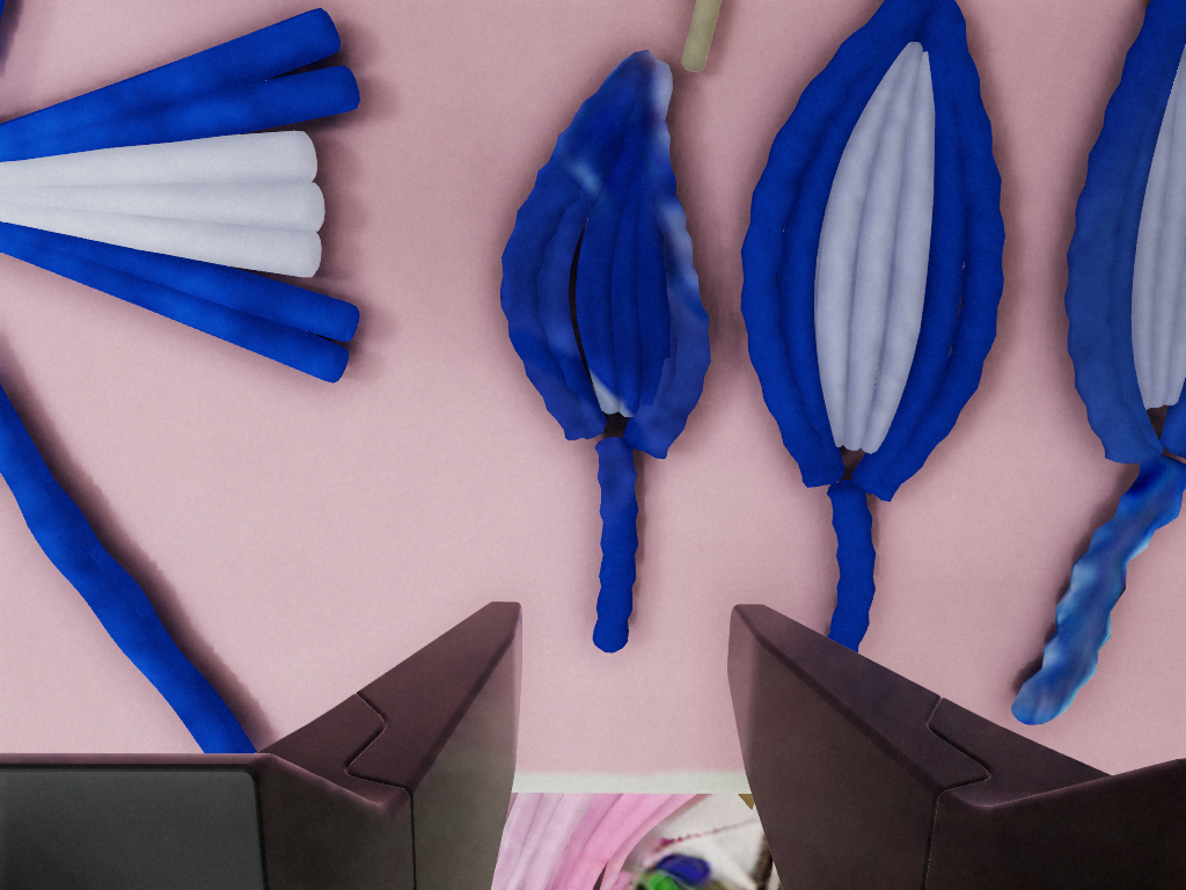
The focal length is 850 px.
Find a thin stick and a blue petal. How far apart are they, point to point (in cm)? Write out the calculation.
Thin stick: at (698, 37), depth ≈ 11.8 cm
Blue petal: at (615, 133), depth ≈ 11.8 cm
Difference in the image plane ≈ 1.8 cm
Depth difference = 11.8 - 11.8 = 0.0 cm
Straight-line distance = sqrt(difference in the image plane^2 + depth difference^2) = sqrt(1.8^2 + 0.0^2) = 1.8 cm
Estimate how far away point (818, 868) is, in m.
0.08
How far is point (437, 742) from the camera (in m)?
0.07
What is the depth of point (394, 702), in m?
0.07
